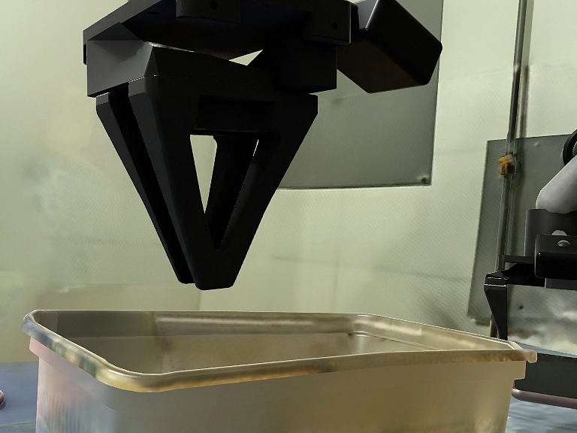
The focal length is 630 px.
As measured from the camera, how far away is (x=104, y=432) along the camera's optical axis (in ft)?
0.90

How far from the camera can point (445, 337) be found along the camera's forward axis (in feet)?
1.53

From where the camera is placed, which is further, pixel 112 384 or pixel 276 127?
pixel 112 384

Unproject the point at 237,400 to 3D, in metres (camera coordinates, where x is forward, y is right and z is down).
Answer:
(0.276, -0.022, 0.080)

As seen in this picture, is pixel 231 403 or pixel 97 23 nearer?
pixel 97 23

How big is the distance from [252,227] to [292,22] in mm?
76

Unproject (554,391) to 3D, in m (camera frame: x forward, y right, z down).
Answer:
(0.480, 0.203, 0.133)

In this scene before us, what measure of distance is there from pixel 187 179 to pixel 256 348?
28.6cm

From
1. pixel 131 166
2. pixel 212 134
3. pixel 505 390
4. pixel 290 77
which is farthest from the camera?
pixel 505 390

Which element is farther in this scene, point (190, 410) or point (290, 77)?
point (190, 410)

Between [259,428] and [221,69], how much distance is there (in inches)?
6.61

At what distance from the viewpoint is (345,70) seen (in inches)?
11.64

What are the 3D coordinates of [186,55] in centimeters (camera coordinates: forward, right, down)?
(20.4, -3.3, -5.2)

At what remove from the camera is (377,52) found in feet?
0.88

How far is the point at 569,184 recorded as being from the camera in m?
0.56

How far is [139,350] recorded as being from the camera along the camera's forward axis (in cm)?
42.6

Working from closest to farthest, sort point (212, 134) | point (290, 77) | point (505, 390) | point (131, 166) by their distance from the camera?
1. point (290, 77)
2. point (131, 166)
3. point (212, 134)
4. point (505, 390)

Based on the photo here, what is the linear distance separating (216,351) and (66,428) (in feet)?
0.49

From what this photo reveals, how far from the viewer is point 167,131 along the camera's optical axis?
20.6 centimetres

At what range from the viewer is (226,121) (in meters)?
0.22

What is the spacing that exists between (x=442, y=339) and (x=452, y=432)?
10.8 centimetres

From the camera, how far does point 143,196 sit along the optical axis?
0.791 feet

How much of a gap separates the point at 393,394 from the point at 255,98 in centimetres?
19.5
